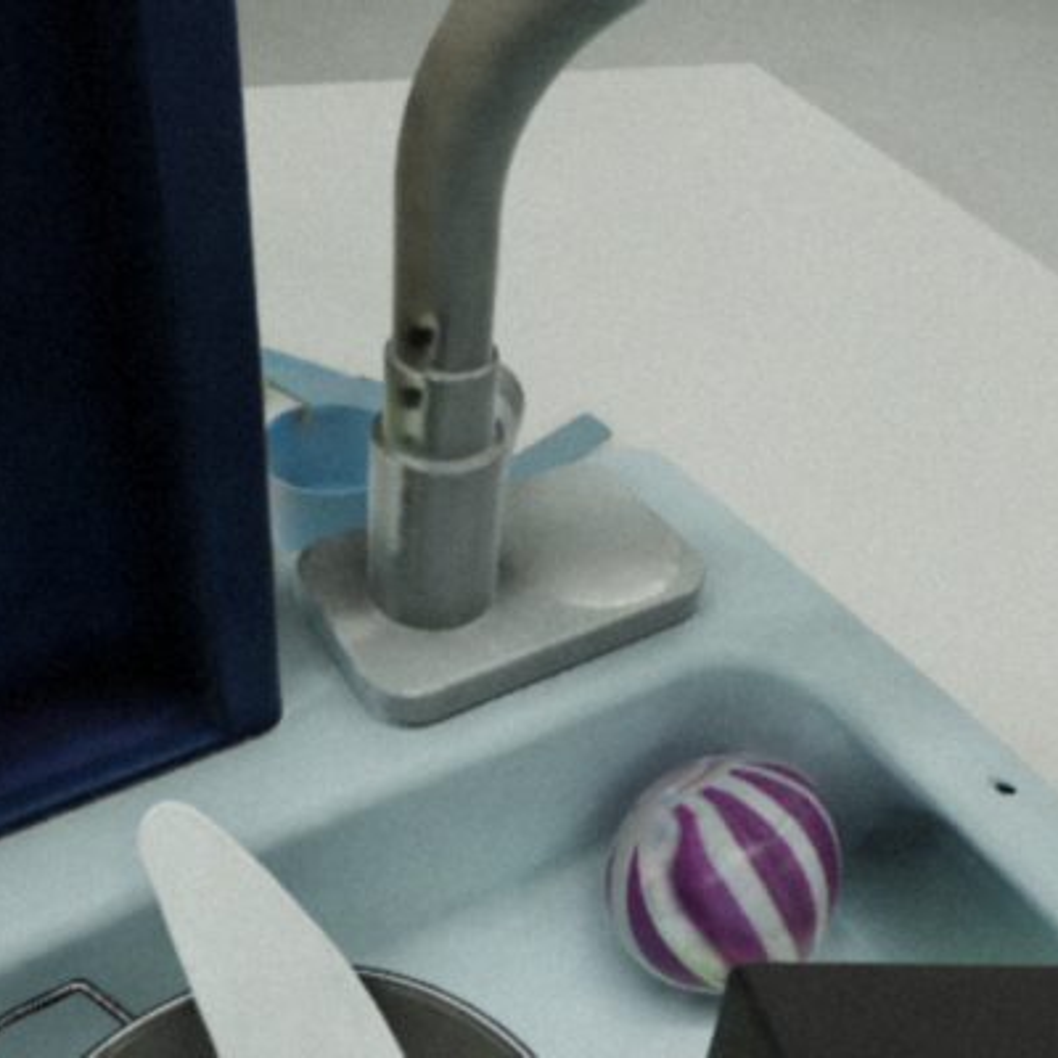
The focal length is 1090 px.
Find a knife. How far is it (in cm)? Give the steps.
Position in the image: (236, 982)
Opposite edges: (190, 983), (306, 914)
Size in the image = sqrt((306 - 190)^2 + (983 - 914)^2) = 135 px
True size ≈ 2.0 cm
Depth = focal length * true size / size in the image = 1090 * 2.0 / 135 = 16.1 cm
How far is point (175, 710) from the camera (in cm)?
22.6
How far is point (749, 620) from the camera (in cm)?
25.5
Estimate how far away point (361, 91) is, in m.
0.79
